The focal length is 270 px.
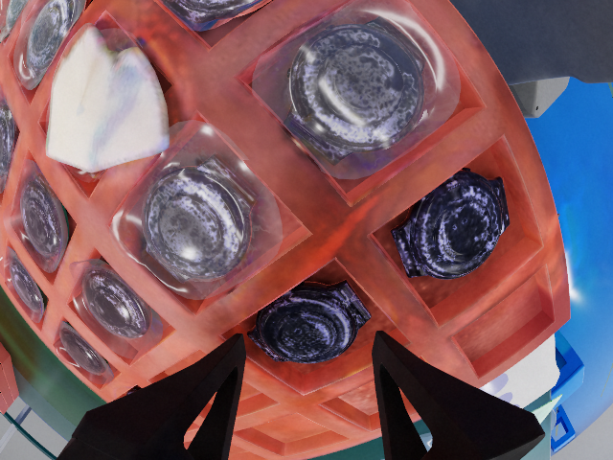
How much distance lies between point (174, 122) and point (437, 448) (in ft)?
0.40

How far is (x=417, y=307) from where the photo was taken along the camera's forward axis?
102 mm

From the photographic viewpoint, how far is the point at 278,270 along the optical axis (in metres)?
0.10

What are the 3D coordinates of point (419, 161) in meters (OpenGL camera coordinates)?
(0.038, 0.023, -0.082)

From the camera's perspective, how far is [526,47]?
16.2 centimetres

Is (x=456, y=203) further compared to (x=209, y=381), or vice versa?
(x=456, y=203)

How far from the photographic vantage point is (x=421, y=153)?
81 millimetres

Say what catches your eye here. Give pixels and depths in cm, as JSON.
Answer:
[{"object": "dark round watch", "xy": [314, 318], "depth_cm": 10.7}, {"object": "white cloth", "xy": [109, 123], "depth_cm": 6.7}]

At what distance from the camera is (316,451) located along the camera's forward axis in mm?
156

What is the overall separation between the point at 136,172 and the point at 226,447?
0.359 feet

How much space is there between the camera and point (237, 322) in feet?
0.35

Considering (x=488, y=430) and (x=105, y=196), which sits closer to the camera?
(x=488, y=430)

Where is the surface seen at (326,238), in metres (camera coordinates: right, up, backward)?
(0.007, -0.003, -0.092)

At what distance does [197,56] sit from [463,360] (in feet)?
0.61

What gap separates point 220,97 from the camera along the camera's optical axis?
2.98 inches

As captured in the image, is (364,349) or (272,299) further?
(364,349)

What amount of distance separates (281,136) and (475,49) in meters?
0.08

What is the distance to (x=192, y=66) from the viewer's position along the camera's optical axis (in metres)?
0.07
